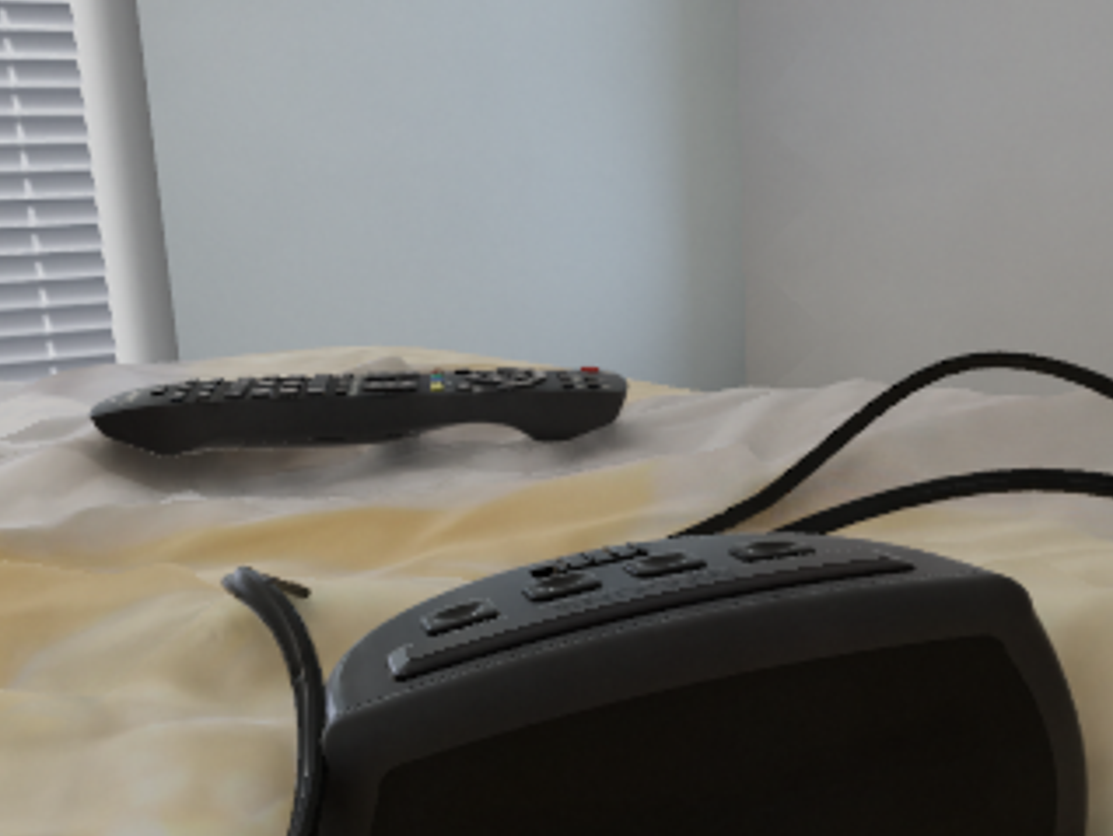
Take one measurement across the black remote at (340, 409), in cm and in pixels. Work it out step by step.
Real size ~ 20.1 cm
Endpoints: (91, 417), (626, 402)
Size in the image = sqrt((626 - 91)**2 + (417 - 402)**2) = 535 px
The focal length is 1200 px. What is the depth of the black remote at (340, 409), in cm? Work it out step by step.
Distance = focal length * real size / size in the image = 1200 * 20.1 / 535 = 45.1 cm
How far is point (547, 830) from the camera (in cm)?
14.3
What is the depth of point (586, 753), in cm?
14.2
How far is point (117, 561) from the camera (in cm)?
35.4
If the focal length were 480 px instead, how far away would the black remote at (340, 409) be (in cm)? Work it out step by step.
Distance = focal length * real size / size in the image = 480 * 20.1 / 535 = 18.0 cm
